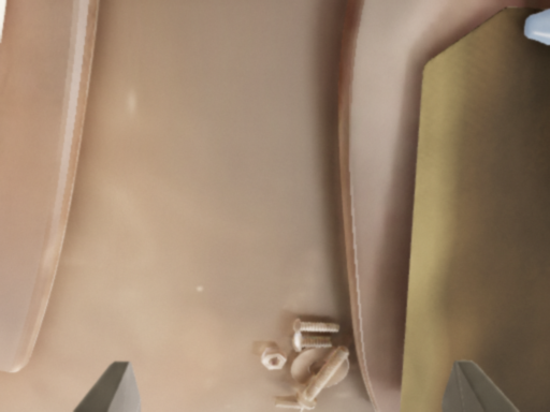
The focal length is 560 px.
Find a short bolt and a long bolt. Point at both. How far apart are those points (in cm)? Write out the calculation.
Short bolt: at (301, 343), depth ≈ 20.6 cm
Long bolt: at (310, 392), depth ≈ 21.9 cm
Difference across the image ≈ 2.3 cm
Depth difference = 21.9 - 20.6 = 1.3 cm
Distance = √(difference across the image² + depth difference²) = √(2.3² + 1.3²) = 2.6 cm
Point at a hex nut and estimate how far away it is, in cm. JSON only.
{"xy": [264, 361], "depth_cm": 21.3}
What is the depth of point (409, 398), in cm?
20.4
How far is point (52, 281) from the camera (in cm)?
18.6
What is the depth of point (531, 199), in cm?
16.2
